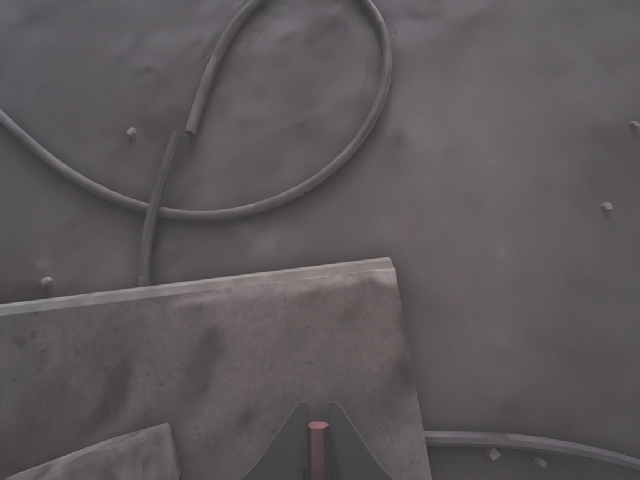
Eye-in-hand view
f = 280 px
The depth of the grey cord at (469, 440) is 10.6 centimetres.
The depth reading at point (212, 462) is 9.2 centimetres.
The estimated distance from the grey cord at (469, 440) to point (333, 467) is 7.5 centimetres.
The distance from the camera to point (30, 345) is 10.3 centimetres.
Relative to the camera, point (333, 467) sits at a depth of 6.0 centimetres.
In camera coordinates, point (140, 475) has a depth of 7.9 centimetres.
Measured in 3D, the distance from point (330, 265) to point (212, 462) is 7.7 centimetres.
